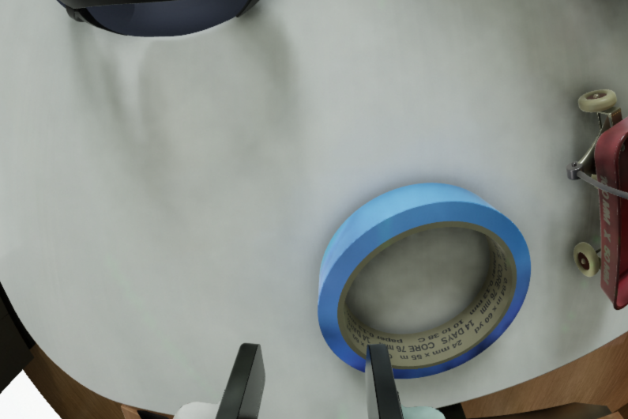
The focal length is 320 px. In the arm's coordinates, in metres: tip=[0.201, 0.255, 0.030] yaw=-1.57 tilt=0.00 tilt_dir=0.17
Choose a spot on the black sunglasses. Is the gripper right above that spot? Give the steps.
Black sunglasses: at (160, 0)
Going straight down, the gripper lands at: (317, 290)
Offset right in the picture ~ -0.049 m
Offset up in the picture ~ 0.125 m
Picture right, in the arm's axes = (cos(yaw), sin(yaw)) = (cos(-1.57), sin(-1.57)) = (0.001, -1.000)
Picture up, in the arm's axes = (-sin(yaw), cos(yaw)) = (1.000, 0.001)
Move = offset right * picture right + offset up * picture up = -0.049 * (0.001, -1.000) + 0.125 * (1.000, 0.001) = (0.125, 0.049) m
Goal = tip + move = (0.201, 0.255) + (0.125, 0.049) = (0.326, 0.304) m
Distance to move = sqrt(0.125**2 + 0.049**2) = 0.134 m
Lined up (within 0.02 m)? 0.134 >= 0.02, so no
